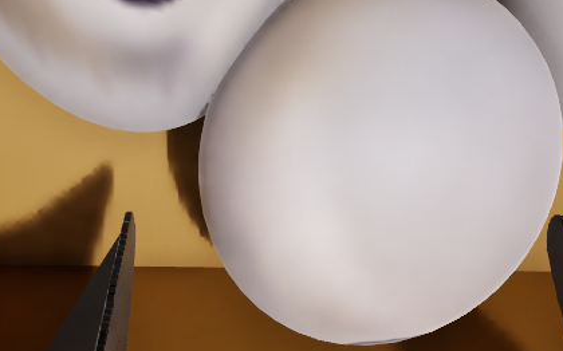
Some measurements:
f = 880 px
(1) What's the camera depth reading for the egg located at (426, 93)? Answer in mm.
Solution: about 86 millimeters
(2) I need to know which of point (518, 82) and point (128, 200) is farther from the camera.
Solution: point (128, 200)
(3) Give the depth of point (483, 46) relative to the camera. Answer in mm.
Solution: about 90 millimeters
